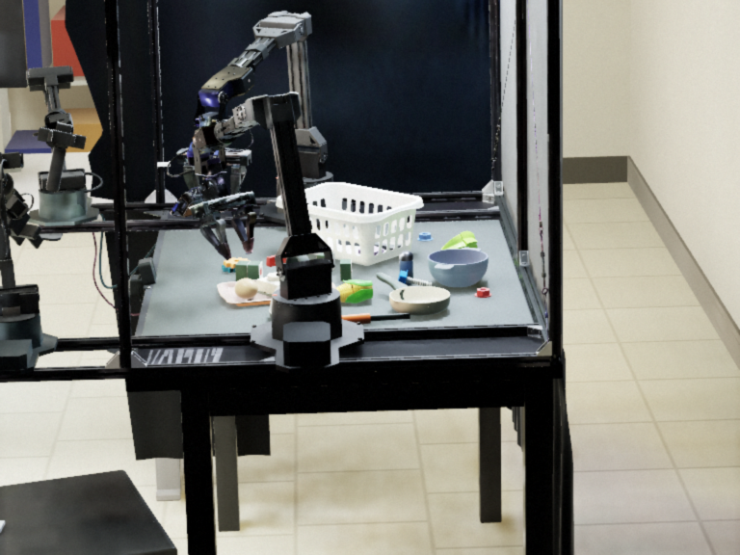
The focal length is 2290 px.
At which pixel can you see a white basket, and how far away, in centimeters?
[359,235], 463.0 centimeters

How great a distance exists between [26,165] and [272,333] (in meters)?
1.870

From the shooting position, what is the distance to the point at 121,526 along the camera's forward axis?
4.012m

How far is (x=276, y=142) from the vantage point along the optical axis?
408.6 cm

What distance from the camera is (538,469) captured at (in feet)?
13.438

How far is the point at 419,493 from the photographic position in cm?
551.6

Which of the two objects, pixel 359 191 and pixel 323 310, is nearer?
pixel 323 310

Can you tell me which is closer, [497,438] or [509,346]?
[509,346]

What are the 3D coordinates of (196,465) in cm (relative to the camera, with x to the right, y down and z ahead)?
(-31.0, 33.6, 407.4)

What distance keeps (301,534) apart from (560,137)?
1.671 meters

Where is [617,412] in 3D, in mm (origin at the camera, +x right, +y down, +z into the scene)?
(654, 358, 6049)

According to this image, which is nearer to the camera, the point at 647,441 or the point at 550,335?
the point at 550,335

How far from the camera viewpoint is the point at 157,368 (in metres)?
3.992

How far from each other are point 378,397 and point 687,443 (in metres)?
1.929

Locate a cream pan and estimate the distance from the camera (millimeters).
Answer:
(418, 301), 4399 millimeters

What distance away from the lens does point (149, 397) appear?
17.490ft

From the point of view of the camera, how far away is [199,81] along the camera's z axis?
509.2 cm

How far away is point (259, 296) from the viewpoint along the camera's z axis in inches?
175.33

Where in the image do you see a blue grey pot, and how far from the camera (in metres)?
(466, 263), 4.567 metres

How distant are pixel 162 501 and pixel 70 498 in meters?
1.367

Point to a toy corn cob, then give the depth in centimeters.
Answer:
(365, 291), 439.6 centimeters
